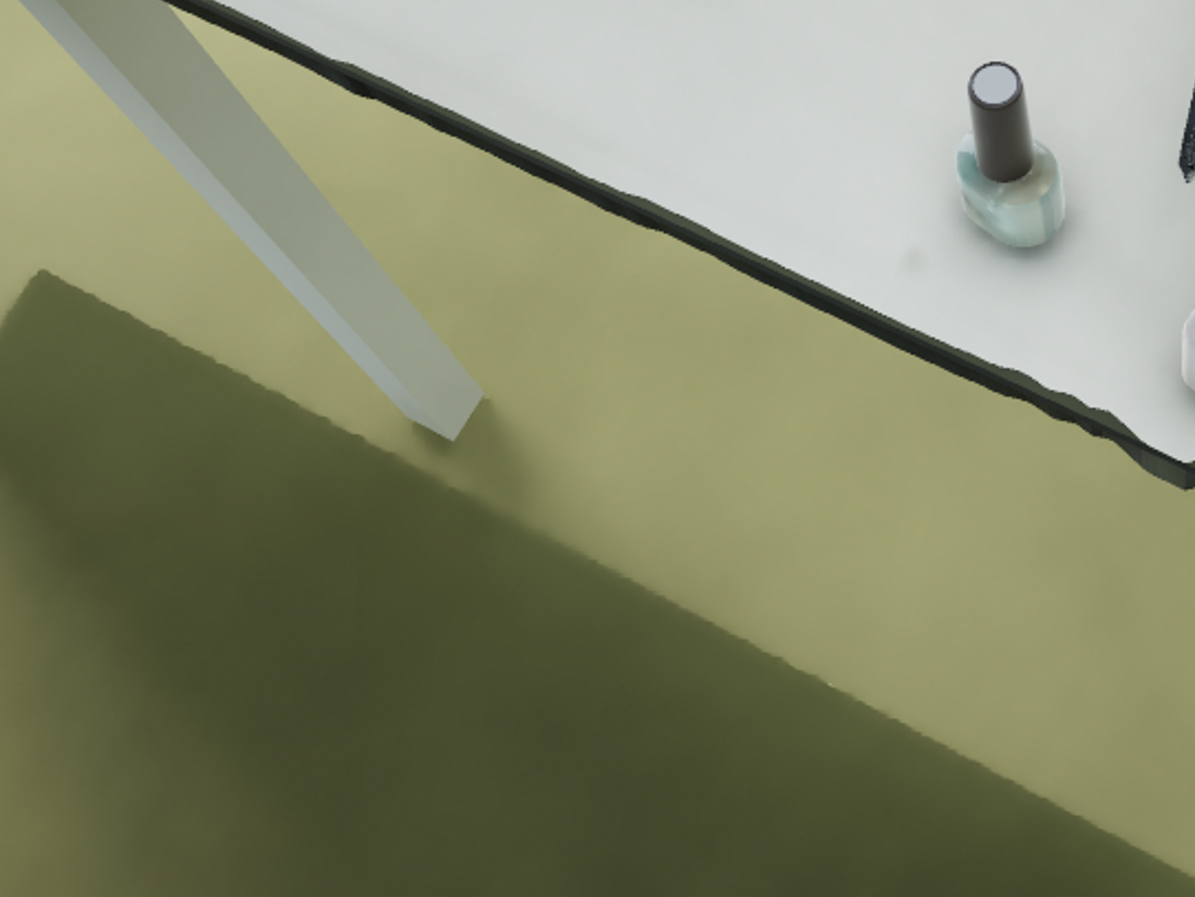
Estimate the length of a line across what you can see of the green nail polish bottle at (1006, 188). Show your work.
Physical size ~ 3.1 cm
Opposite edges: (959, 188), (1062, 188)
Apparent size = 1062 - 959 = 103 px
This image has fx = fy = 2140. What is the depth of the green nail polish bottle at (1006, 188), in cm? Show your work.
Distance = focal length * physical size / apparent size = 2140 * 3.1 / 103 = 64.4 cm
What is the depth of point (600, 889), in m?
1.355
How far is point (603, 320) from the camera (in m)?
1.494
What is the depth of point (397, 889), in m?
1.372
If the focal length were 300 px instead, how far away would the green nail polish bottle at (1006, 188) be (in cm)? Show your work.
Distance = focal length * physical size / apparent size = 300 * 3.1 / 103 = 9.0 cm
